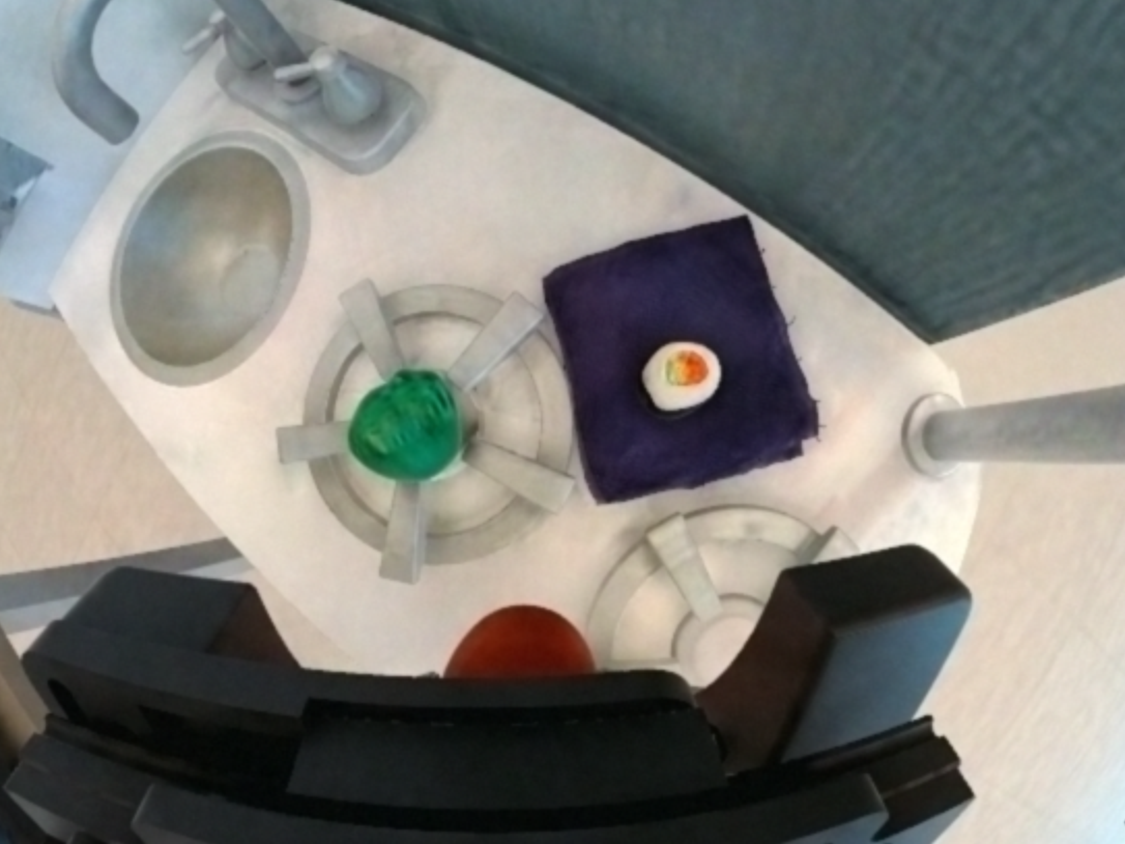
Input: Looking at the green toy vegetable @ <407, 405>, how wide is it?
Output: About 1.7 inches, judging by the image.
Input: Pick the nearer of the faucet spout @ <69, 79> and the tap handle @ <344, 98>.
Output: Pretty sure it's the faucet spout.
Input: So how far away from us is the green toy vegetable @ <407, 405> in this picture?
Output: I'd estimate 8.2 inches.
